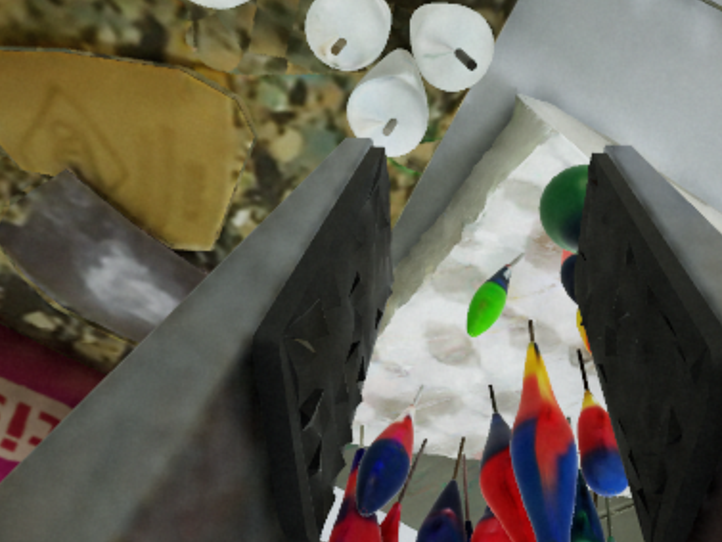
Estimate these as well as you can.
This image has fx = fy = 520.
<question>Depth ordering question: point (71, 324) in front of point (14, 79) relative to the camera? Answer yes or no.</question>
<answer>No.</answer>
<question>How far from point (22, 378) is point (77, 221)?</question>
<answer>Roughly 65 mm.</answer>
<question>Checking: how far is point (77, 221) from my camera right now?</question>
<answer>Roughly 206 mm.</answer>
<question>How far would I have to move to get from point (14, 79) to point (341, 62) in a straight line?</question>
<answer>Roughly 133 mm.</answer>
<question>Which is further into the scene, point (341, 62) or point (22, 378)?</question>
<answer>Point (22, 378).</answer>
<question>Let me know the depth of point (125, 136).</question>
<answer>Roughly 186 mm.</answer>
